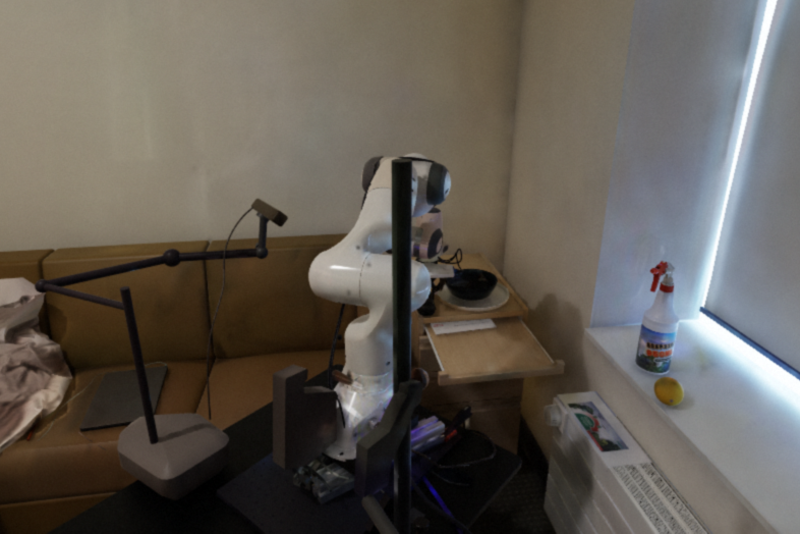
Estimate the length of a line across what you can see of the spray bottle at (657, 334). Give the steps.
Physical span ≈ 22.8 cm
Opposite edges: (650, 373), (666, 292)
Apparent span = √((666 − 650)² + (373 − 292)²) = 83 px
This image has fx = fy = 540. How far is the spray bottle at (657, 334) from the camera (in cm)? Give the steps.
Depth = focal length × physical span ÷ apparent span = 540 × 22.8 ÷ 83 = 148.3 cm
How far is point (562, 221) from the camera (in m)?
1.837
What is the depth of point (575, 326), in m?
1.776
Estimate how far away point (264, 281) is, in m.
2.101
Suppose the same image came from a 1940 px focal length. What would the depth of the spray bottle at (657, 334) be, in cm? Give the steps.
Depth = focal length × physical span ÷ apparent span = 1940 × 22.8 ÷ 83 = 532.9 cm
